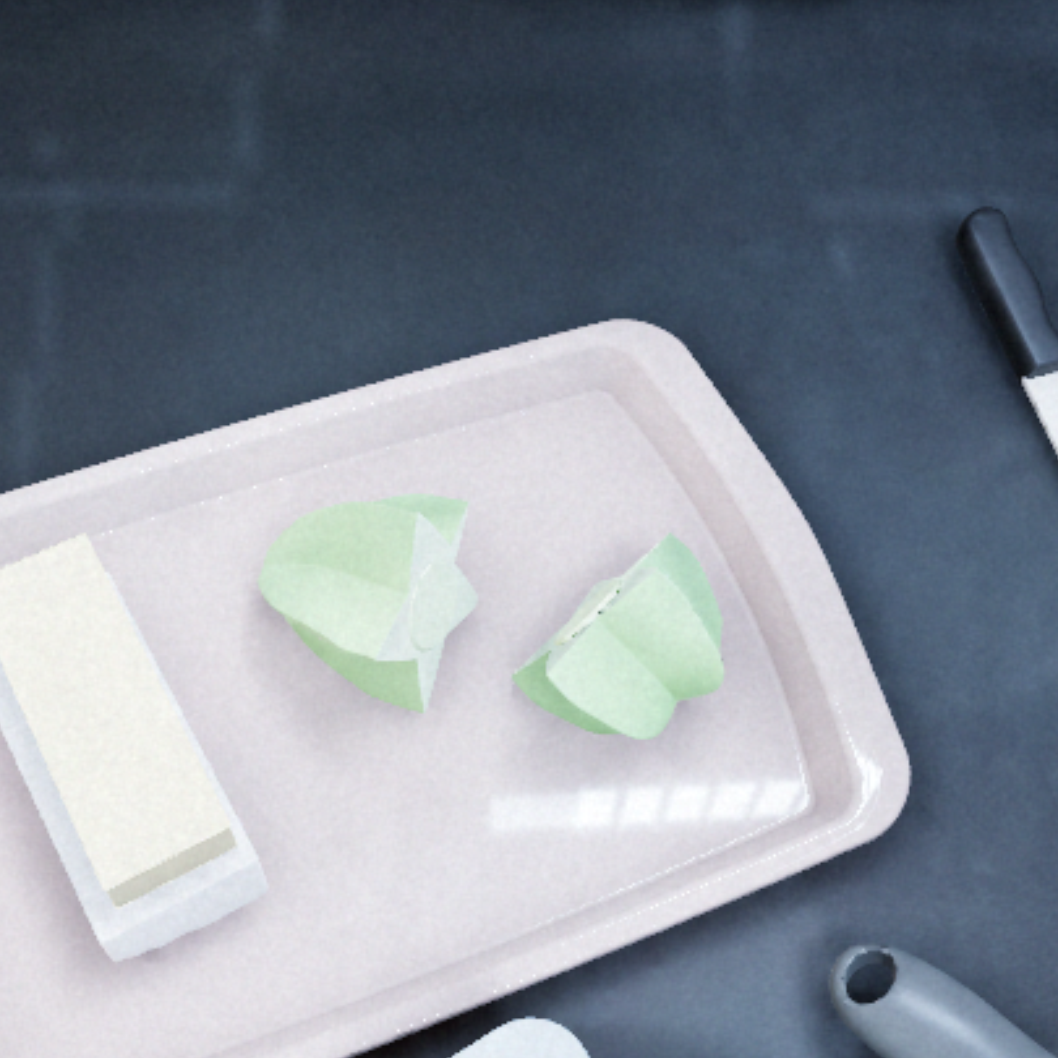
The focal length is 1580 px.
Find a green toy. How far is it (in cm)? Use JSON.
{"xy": [636, 646], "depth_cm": 33.4}
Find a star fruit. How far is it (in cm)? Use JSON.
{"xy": [403, 552], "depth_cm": 33.1}
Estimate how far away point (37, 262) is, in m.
0.418
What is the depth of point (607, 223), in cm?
44.0
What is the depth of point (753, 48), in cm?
48.2
